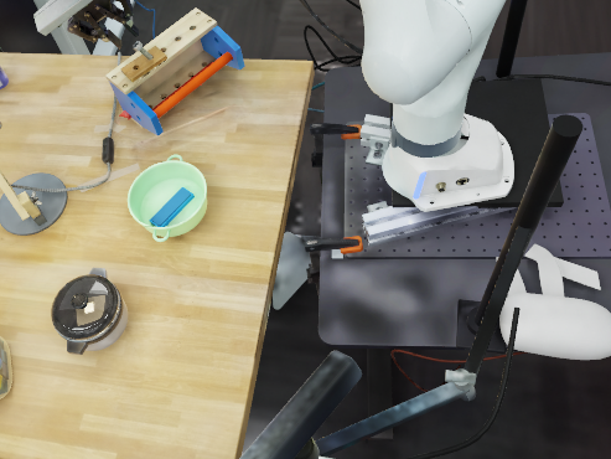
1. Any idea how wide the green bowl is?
0.15 m
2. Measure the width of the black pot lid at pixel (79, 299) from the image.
0.12 m
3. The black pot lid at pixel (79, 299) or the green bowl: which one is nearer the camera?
The black pot lid
